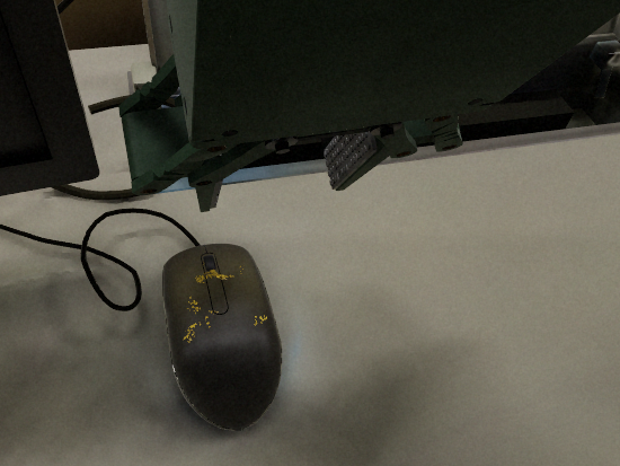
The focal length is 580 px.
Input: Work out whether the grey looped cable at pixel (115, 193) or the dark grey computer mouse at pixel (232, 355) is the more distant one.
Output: The grey looped cable.
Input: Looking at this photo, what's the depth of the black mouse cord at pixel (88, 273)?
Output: 33.5 cm.
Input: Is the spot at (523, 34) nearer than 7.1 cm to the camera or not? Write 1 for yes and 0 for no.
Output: 0
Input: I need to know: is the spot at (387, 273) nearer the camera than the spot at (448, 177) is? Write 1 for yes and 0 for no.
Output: 1
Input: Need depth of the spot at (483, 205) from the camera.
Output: 43.4 cm.
